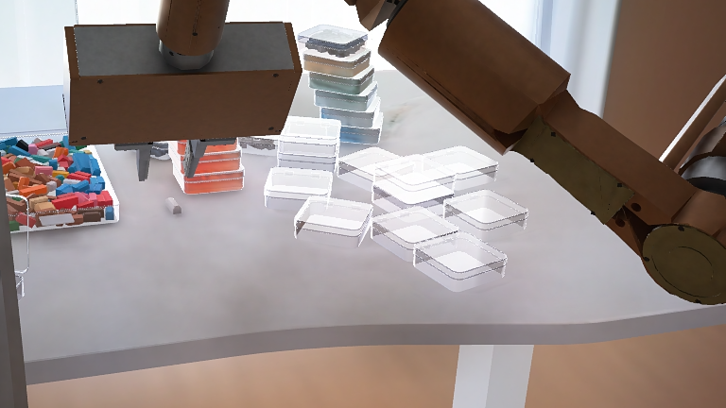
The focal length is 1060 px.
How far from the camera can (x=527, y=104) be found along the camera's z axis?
56.5 centimetres

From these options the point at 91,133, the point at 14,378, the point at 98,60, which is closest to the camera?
the point at 14,378

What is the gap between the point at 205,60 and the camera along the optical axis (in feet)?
2.316

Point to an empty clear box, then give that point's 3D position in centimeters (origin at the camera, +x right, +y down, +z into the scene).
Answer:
(467,265), at (7.8, 4.6, 79.3)

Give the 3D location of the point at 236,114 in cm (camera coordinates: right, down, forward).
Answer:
(-9.1, -6.4, 75.9)

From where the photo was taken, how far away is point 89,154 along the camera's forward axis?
97.1 centimetres

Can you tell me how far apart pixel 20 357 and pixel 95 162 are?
80.5cm

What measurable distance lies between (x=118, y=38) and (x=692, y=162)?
1.230ft

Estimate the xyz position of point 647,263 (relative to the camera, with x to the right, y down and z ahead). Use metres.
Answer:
(0.159, 0.033, 0.590)

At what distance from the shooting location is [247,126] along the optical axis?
2.545 ft

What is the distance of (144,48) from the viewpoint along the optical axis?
705 millimetres

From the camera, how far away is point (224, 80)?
718 millimetres

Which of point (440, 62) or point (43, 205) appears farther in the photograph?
point (43, 205)

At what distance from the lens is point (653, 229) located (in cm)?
57.3

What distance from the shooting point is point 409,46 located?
1.902 feet

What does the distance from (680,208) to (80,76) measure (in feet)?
1.247

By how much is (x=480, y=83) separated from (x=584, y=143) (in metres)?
0.065

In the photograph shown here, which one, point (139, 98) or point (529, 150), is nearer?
point (529, 150)
